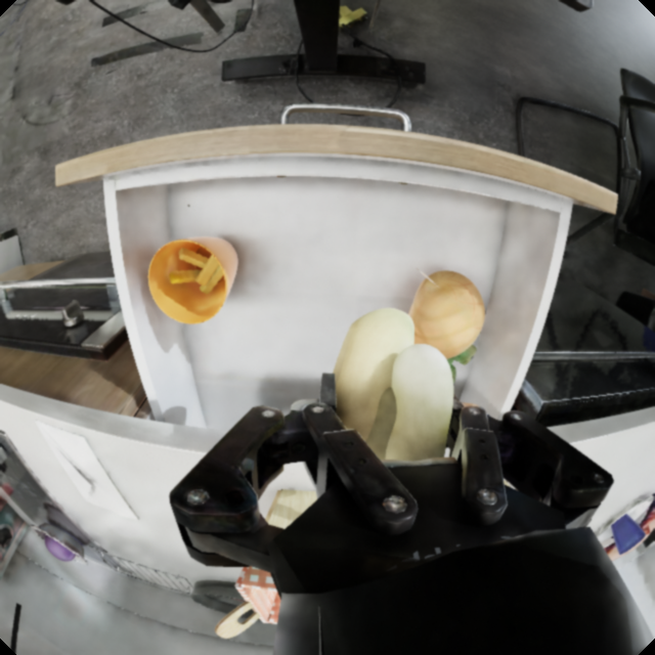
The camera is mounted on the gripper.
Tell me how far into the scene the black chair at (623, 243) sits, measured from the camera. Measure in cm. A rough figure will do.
Around 52 cm

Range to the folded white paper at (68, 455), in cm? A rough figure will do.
Around 25 cm

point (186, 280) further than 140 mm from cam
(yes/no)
Yes

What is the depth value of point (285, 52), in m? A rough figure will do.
Around 0.71 m

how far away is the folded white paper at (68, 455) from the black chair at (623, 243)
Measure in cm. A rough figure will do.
Around 115 cm

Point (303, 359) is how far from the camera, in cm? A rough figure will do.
Around 37 cm

